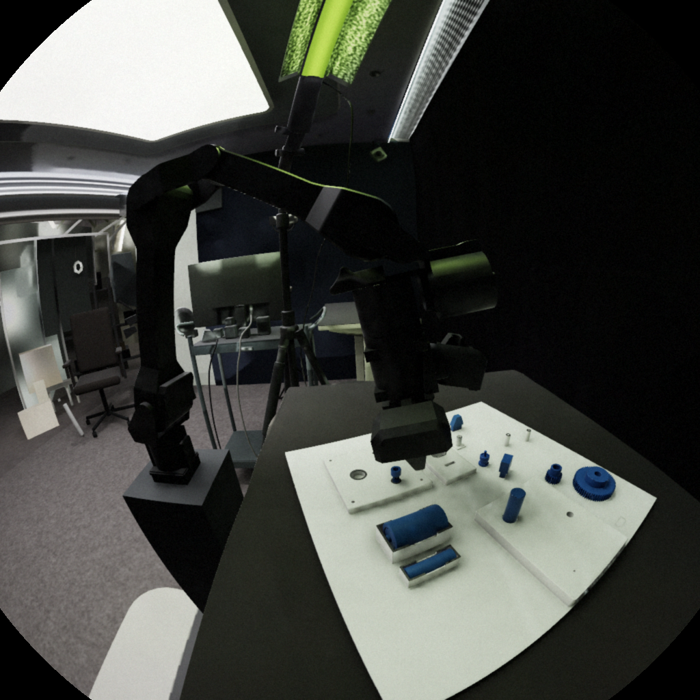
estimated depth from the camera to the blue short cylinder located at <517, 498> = 233 mm
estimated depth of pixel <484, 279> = 236 mm
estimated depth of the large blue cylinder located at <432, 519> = 248 mm
